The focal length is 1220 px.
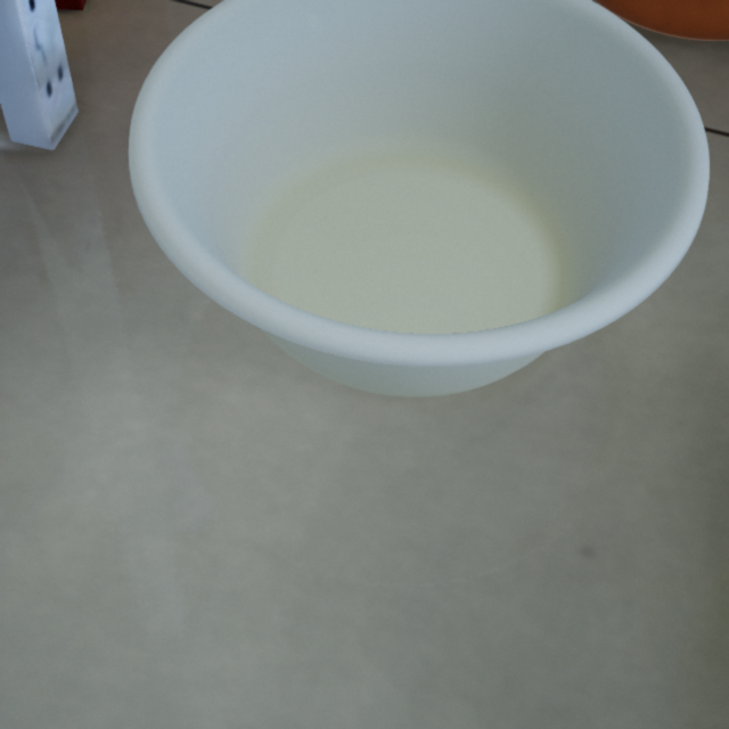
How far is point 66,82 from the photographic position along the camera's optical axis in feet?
2.47

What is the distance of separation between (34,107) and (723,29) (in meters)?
0.45

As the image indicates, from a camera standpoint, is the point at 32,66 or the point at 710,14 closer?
the point at 32,66

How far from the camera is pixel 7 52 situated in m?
0.70

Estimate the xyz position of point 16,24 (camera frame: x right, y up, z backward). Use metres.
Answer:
(-0.195, 0.191, -0.683)

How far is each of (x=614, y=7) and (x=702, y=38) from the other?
6.3 centimetres

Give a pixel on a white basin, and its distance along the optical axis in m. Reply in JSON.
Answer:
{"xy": [469, 179], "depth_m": 0.750}

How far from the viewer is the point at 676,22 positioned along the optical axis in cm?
81.5

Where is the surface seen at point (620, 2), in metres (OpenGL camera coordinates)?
(0.173, 0.245, -0.826)

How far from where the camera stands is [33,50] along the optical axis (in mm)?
701

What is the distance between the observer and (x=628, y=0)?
0.82m

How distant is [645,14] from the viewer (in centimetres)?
82.1

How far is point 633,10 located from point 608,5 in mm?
21

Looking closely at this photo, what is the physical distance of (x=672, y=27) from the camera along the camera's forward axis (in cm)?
82.2

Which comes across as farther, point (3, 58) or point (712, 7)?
point (712, 7)

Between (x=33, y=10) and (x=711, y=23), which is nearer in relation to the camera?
(x=33, y=10)

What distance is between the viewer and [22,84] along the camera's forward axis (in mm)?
720
